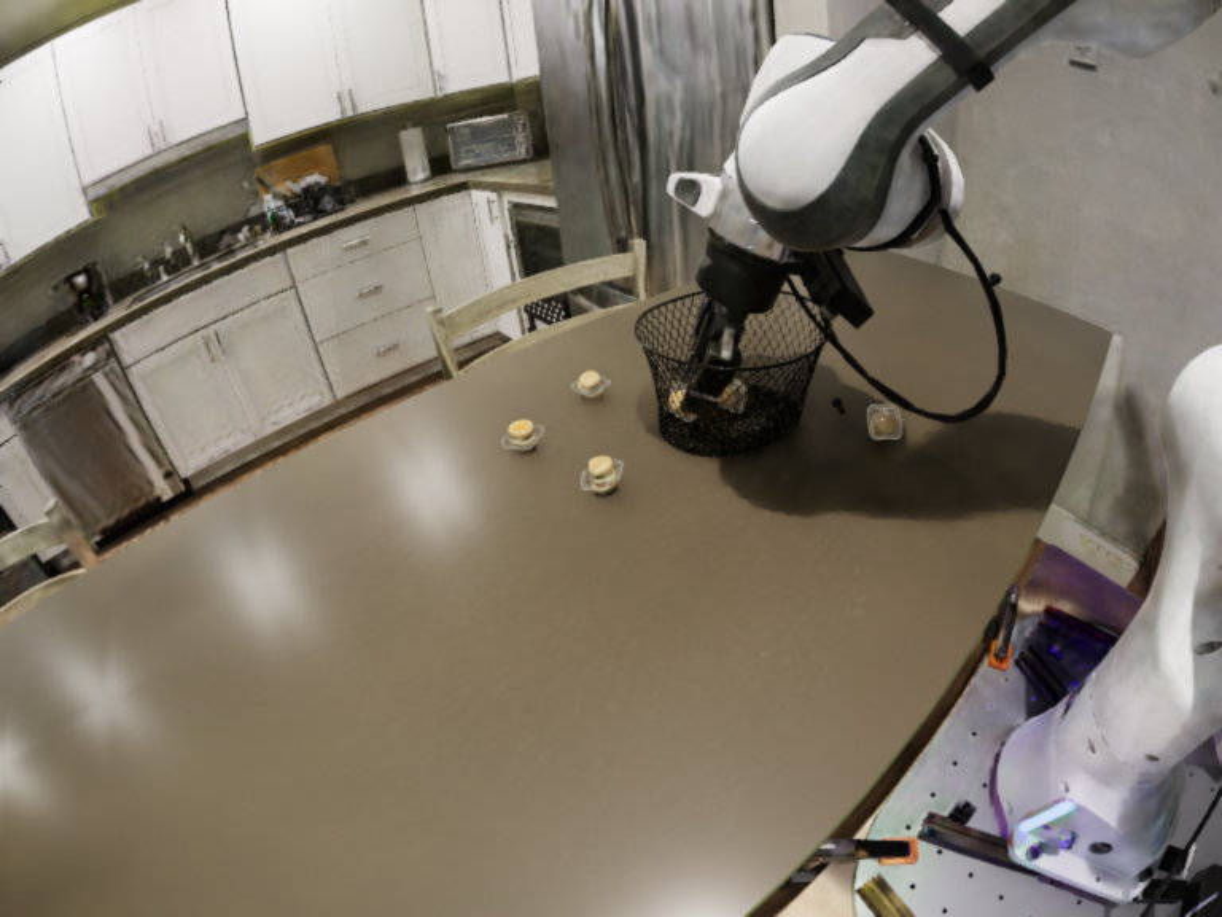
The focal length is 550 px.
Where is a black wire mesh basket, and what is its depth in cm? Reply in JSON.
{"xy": [810, 370], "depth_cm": 47.9}
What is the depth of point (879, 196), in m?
0.235
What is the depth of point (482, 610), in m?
0.400
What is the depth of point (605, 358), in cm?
70.1
